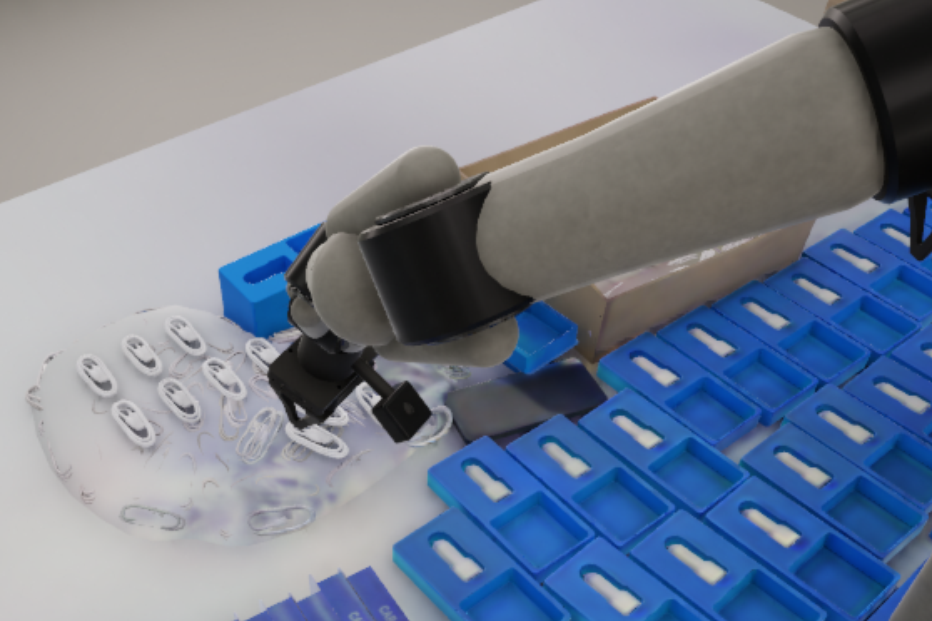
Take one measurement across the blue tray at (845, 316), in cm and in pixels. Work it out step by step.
Physical span ≈ 16.5 cm
Edge pixels: (791, 263), (897, 347)
Apparent span = √((897 - 791)² + (347 - 263)²) = 135 px
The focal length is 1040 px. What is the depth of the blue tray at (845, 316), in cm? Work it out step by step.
Depth = focal length · physical span / apparent span = 1040 · 16.5 / 135 = 127.1 cm
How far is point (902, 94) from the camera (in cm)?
40.8
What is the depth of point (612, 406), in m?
1.100
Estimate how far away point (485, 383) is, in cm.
114.6
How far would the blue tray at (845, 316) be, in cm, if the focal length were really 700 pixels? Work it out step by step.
Depth = focal length · physical span / apparent span = 700 · 16.5 / 135 = 85.6 cm
